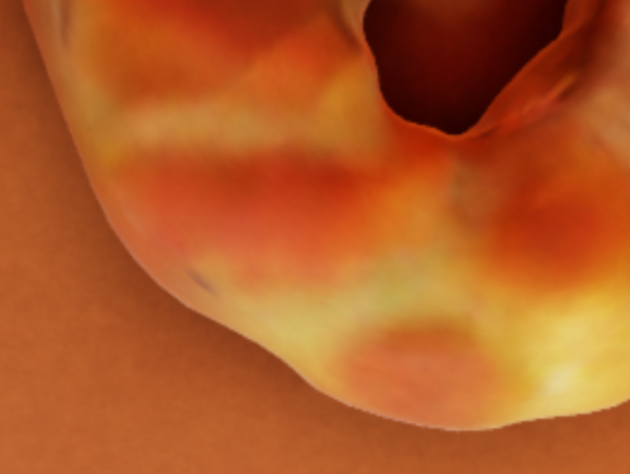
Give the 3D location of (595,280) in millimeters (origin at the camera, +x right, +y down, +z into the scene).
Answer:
(32, 5, 169)

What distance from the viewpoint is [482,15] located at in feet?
0.651

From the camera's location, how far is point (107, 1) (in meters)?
0.160

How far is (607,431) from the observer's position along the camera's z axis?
20.1 cm

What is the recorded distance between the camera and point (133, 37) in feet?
0.526

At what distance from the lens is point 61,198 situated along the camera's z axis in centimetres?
18.1

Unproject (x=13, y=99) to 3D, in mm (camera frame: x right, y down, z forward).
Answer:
(-36, -17, 180)

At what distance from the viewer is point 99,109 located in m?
0.163

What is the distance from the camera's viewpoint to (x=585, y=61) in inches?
7.07

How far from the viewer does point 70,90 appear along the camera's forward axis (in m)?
0.165

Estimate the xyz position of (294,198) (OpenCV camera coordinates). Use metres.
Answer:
(-0.002, -0.004, 0.161)

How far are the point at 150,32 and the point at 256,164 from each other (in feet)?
0.059

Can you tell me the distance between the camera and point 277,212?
6.31 inches
